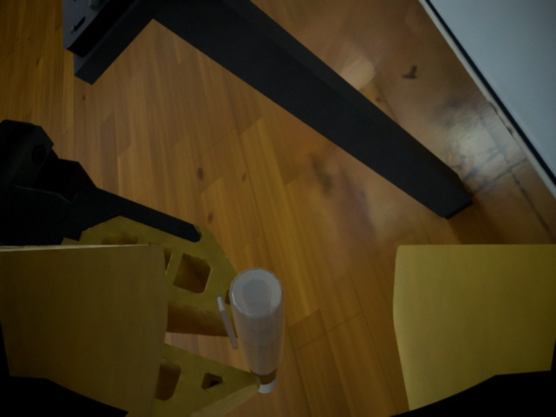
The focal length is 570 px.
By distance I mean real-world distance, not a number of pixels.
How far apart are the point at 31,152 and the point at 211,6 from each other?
0.258 meters

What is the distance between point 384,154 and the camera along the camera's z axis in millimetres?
584

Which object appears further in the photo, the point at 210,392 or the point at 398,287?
the point at 210,392

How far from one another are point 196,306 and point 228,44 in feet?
1.015

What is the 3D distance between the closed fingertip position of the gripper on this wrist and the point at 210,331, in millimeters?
99

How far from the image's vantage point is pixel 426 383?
7.6 cm

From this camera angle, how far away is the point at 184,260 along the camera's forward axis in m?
0.177

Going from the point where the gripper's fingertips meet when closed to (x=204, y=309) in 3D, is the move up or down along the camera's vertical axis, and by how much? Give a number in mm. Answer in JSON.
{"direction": "down", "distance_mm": 19}

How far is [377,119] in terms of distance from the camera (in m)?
0.558

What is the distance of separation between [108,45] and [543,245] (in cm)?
31.5

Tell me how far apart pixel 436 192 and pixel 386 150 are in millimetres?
114

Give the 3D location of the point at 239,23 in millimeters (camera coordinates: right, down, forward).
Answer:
(-28, -137, 425)

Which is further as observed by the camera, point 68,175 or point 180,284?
point 68,175

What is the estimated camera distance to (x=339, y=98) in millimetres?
509

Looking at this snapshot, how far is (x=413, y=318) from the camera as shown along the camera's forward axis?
85 millimetres

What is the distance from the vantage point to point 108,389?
6.2 centimetres

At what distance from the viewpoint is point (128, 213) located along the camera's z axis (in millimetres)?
175

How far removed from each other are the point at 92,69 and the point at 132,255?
0.282 metres

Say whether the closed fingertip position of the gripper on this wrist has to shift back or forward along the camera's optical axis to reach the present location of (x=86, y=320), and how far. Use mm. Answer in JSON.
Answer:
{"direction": "back", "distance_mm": 45}

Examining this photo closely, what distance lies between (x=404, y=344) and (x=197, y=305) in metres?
0.090

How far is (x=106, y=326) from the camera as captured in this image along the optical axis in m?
0.062

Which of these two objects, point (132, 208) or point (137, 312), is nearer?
point (137, 312)

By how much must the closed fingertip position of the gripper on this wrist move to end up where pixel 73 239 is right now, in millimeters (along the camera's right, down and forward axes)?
(-60, -2, 67)

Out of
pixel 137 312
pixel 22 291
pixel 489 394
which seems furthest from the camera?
pixel 137 312

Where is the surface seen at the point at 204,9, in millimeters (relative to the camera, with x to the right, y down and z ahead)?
(-52, -142, 410)

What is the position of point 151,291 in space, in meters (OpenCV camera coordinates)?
(-0.019, 0.013, 0.088)

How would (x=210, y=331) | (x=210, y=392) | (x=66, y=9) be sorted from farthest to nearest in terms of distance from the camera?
1. (x=66, y=9)
2. (x=210, y=331)
3. (x=210, y=392)
